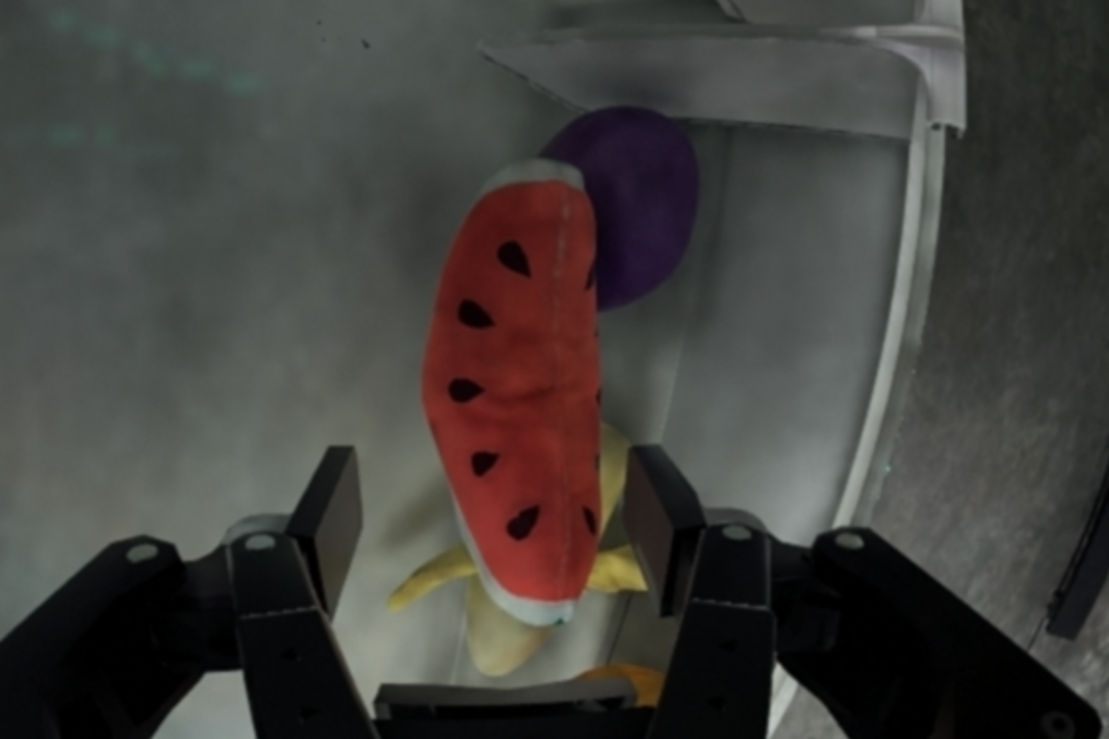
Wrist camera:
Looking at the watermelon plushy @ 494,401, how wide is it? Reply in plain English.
The physical width of the watermelon plushy @ 494,401 comes out to 0.055 m.
